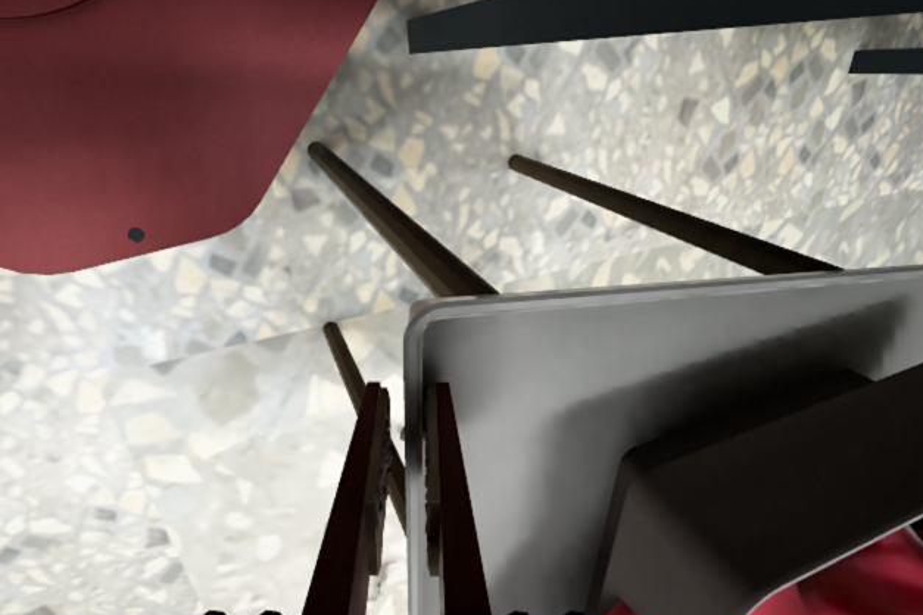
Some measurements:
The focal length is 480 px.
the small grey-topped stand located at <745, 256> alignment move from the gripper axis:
28cm right / 6cm down
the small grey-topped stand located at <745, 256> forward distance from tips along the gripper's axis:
28cm
